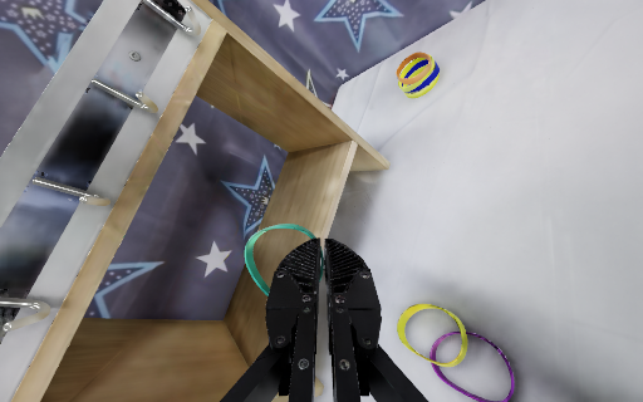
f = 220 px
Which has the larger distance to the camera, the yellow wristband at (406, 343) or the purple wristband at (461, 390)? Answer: The yellow wristband
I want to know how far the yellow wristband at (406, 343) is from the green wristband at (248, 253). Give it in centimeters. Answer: 22.1 centimeters
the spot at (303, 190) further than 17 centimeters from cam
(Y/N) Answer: Y
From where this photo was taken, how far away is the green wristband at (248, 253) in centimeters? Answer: 18.7 centimeters
